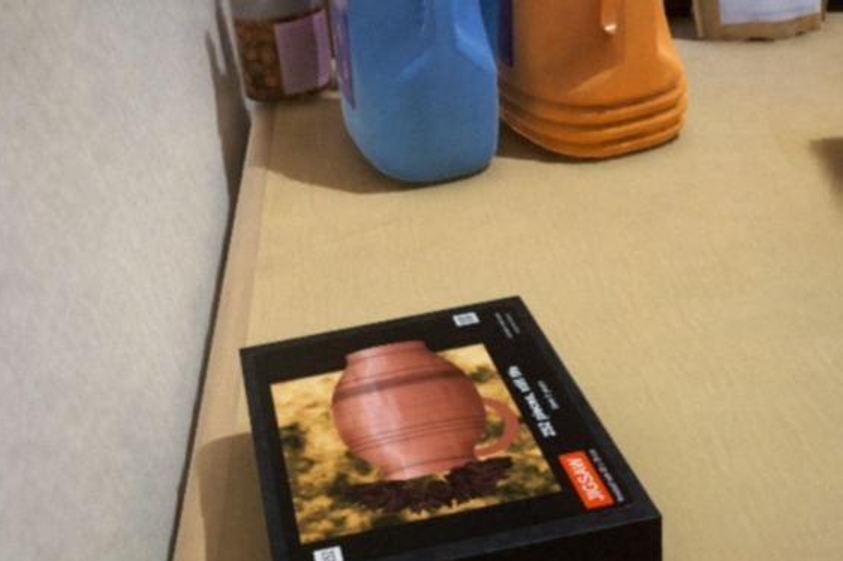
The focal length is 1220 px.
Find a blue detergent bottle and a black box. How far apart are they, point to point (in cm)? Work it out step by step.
Blue detergent bottle: at (397, 97), depth ≈ 86.5 cm
Black box: at (406, 463), depth ≈ 50.2 cm
Gap in the image plane ≈ 22.8 cm
Depth gap = 86.5 − 50.2 = 36.3 cm
Straight-line distance = √(gap in the image plane² + depth gap²) = √(22.8² + 36.3²) = 42.9 cm
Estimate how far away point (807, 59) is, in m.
1.049
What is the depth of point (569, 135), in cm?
89.9
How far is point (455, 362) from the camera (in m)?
0.568
